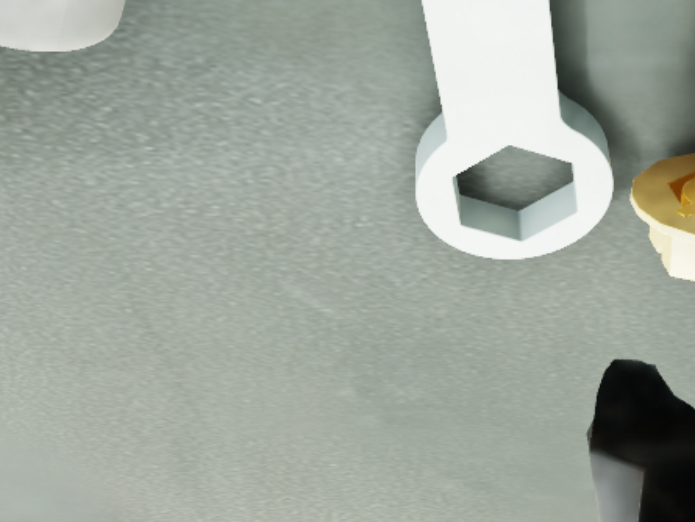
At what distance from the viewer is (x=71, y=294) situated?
290mm

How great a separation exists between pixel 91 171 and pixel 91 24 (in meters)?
0.07

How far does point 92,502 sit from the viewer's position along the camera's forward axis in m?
0.35

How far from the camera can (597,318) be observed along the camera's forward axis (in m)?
0.29

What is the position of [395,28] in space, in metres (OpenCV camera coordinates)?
(0.009, -0.042, 0.233)

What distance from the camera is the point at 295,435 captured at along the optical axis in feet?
1.07

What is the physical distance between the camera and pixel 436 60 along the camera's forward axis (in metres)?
0.23

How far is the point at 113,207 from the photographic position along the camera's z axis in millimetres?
269

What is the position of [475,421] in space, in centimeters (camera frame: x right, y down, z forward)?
(3.2, 4.0, 32.2)

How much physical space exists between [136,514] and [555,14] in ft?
0.64

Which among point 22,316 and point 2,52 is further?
point 22,316

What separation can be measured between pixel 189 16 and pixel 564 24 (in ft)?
0.22

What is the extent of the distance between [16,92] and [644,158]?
0.400 ft

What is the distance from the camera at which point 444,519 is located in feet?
1.17

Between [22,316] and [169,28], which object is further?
[22,316]

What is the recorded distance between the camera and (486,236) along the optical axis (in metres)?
0.26

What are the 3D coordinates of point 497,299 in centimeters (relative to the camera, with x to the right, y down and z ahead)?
(3.3, 0.9, 28.7)

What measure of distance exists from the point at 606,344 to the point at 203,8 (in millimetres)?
126

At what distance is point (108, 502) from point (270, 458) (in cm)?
5.0

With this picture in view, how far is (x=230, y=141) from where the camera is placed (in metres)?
0.25

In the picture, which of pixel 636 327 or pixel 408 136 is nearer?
pixel 408 136
